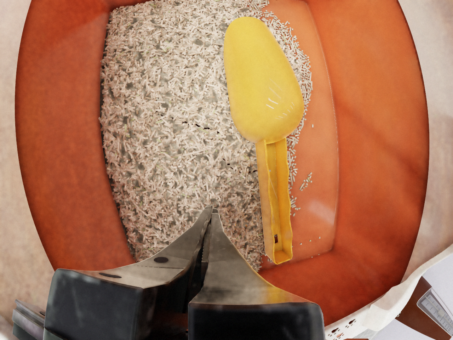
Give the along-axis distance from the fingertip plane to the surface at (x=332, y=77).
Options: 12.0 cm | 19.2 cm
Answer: 12.0 cm
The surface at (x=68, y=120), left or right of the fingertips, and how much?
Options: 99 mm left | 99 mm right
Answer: 99 mm left
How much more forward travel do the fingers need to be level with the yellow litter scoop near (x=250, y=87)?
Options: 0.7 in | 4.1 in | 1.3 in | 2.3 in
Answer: 2.3 in
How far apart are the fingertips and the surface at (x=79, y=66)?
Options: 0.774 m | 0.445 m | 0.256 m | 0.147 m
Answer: 0.147 m
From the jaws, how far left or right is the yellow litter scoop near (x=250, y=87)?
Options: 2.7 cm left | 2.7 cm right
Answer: 2.7 cm right
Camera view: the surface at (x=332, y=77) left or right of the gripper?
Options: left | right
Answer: right
